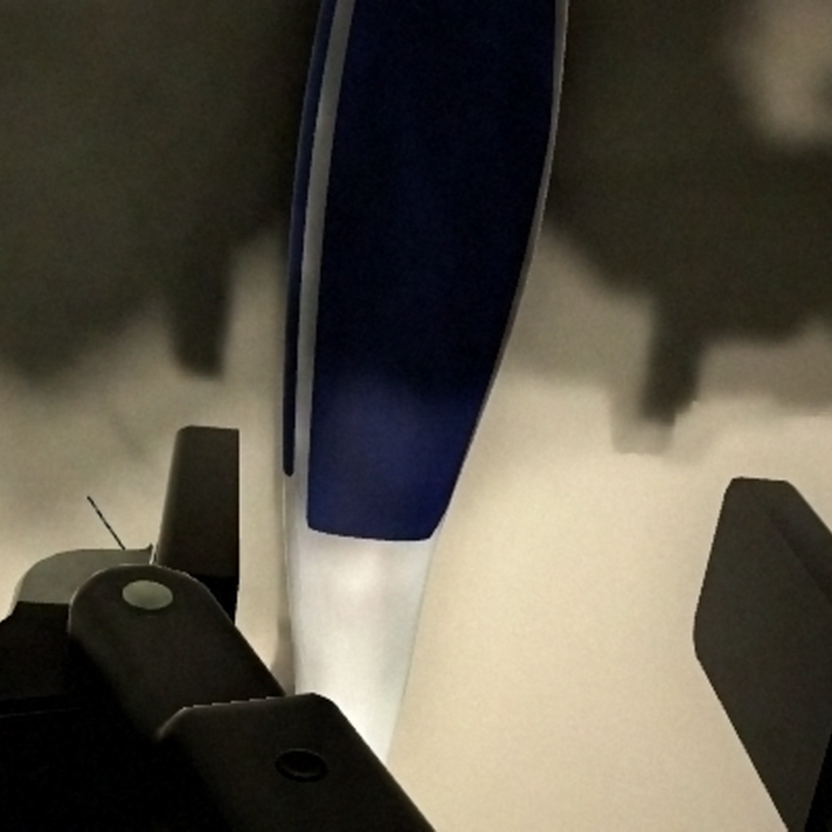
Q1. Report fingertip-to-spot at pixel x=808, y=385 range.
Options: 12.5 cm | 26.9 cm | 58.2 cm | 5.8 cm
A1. 5.8 cm

